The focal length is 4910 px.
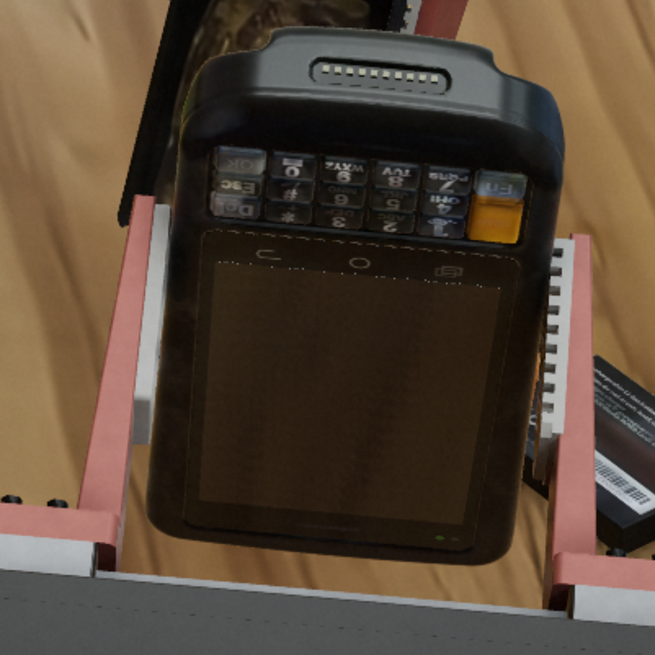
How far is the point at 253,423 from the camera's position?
0.937m

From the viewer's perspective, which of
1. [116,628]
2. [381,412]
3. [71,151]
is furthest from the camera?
[71,151]

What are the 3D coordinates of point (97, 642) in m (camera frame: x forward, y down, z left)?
(0.831, 0.053, 0.039)

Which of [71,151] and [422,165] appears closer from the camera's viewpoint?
[422,165]

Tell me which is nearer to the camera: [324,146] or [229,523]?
[324,146]

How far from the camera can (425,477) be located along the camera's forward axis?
0.949m

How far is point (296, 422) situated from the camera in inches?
36.81

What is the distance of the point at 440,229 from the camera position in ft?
2.870

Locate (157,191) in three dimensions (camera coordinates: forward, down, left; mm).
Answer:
(1227, -34, 42)

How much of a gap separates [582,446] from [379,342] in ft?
0.187

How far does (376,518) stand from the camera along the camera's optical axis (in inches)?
37.94

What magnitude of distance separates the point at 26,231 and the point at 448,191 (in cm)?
64.6

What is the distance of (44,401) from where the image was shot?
1.429 metres

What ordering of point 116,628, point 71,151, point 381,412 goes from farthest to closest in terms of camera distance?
point 71,151
point 381,412
point 116,628

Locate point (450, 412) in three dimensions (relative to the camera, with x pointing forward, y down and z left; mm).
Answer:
(928, 16, -23)

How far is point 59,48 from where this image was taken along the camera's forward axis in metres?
1.587

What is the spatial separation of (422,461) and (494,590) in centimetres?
41.9

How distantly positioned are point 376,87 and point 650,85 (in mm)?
727

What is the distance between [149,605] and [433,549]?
146 millimetres

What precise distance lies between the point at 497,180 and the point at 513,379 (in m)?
0.066

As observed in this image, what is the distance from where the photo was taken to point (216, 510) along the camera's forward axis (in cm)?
96.6

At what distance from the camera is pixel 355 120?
853mm
